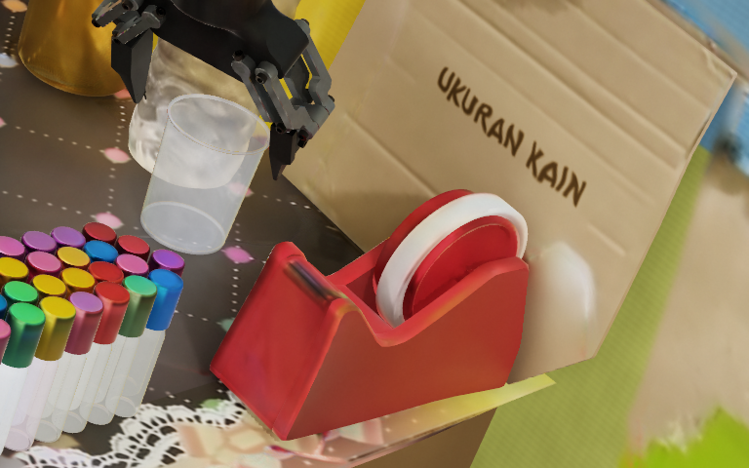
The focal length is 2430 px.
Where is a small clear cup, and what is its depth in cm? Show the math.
Location: (215, 168)
Edges: (186, 253), (225, 99)
Apparent size = √((225 - 186)² + (253 - 99)²) = 159 px
Real size ≈ 8.6 cm
Distance from the camera = focal length × real size / apparent size = 2430 × 8.6 / 159 = 131.4 cm
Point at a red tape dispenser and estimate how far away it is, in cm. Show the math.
Location: (394, 342)
Edges: (214, 354), (528, 275)
Apparent size = √((528 - 214)² + (354 - 275)²) = 324 px
Real size ≈ 16.6 cm
Distance from the camera = focal length × real size / apparent size = 2430 × 16.6 / 324 = 124.5 cm
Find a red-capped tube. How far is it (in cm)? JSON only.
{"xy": [105, 269], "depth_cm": 110.4}
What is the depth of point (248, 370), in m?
1.177
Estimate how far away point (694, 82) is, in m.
1.225
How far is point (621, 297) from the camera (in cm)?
124.6
